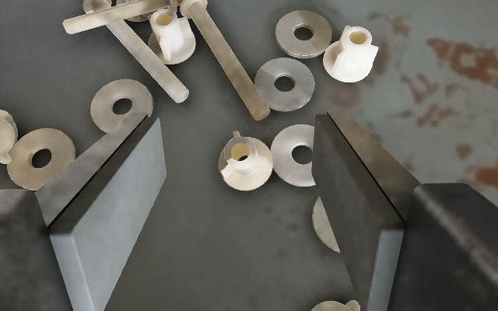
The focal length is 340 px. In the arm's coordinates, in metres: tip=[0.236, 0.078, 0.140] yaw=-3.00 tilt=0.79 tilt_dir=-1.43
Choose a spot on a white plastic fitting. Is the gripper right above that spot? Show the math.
White plastic fitting: pixel (355, 50)
Spot straight below the gripper: (243, 196)
Error right in the image ≈ 0.051 m
Error up in the image ≈ 0.061 m
Image right, in the arm's axes = (cos(yaw), sin(yaw)) = (cos(-3.00), sin(-3.00)) = (-0.990, -0.141)
Image up, in the arm's axes = (-sin(yaw), cos(yaw)) = (0.141, -0.990)
Move = error right * image right + error up * image up = 0.051 * (-0.990, -0.141) + 0.061 * (0.141, -0.990) = (-0.042, -0.068) m
New position = tip + move = (0.236, 0.078) + (-0.042, -0.068) = (0.194, 0.010) m
Length of the move = sqrt((-0.042)^2 + (-0.068)^2) = 0.080 m
Lined up (within 0.02 m)? 0.080 >= 0.02, so no
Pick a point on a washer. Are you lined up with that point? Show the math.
Washer: pixel (126, 88)
Spot straight below the gripper: (243, 196)
Error right in the image ≈ -0.055 m
Error up in the image ≈ 0.052 m
Image right, in the arm's axes = (cos(yaw), sin(yaw)) = (cos(-3.00), sin(-3.00)) = (-0.990, -0.141)
Image up, in the arm's axes = (-sin(yaw), cos(yaw)) = (0.141, -0.990)
Move = error right * image right + error up * image up = -0.055 * (-0.990, -0.141) + 0.052 * (0.141, -0.990) = (0.062, -0.044) m
New position = tip + move = (0.236, 0.078) + (0.062, -0.044) = (0.298, 0.034) m
Length of the move = sqrt(0.062^2 + (-0.044)^2) = 0.076 m
Lined up (within 0.02 m)? 0.076 >= 0.02, so no
